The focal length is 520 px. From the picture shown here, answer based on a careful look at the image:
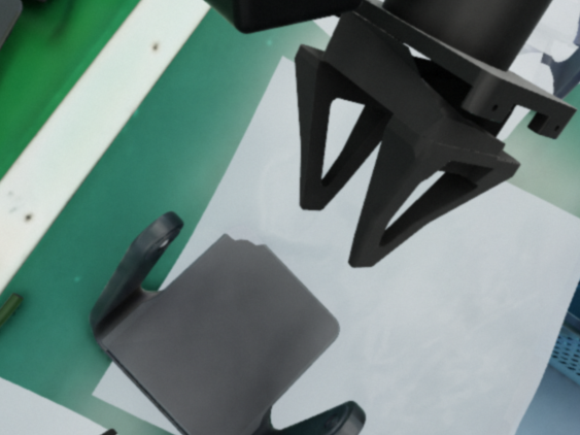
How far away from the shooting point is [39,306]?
16.49 inches

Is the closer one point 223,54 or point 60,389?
point 60,389

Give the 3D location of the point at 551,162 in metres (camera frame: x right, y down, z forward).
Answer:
(0.250, -0.053, 0.494)

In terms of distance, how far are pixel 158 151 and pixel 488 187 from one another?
0.999 ft

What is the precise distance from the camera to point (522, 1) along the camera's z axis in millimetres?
178

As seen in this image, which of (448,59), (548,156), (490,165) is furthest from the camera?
(548,156)

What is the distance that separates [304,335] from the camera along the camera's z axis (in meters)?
0.431

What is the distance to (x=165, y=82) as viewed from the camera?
457mm

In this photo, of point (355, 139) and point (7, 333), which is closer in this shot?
point (355, 139)

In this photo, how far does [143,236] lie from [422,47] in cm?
19.8

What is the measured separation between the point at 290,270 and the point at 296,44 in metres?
0.206

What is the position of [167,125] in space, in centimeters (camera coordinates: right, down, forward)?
(-10.5, -7.9, 45.2)

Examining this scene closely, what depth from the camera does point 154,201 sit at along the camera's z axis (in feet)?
1.449

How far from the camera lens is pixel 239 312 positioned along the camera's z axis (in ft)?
1.403

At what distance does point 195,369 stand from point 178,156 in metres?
0.176

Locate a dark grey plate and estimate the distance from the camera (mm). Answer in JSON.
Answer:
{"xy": [235, 297], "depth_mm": 429}

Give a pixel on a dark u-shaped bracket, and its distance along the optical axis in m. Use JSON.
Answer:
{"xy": [123, 289], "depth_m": 0.358}

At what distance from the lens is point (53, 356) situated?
0.415 metres

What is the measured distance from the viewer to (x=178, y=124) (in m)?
0.454
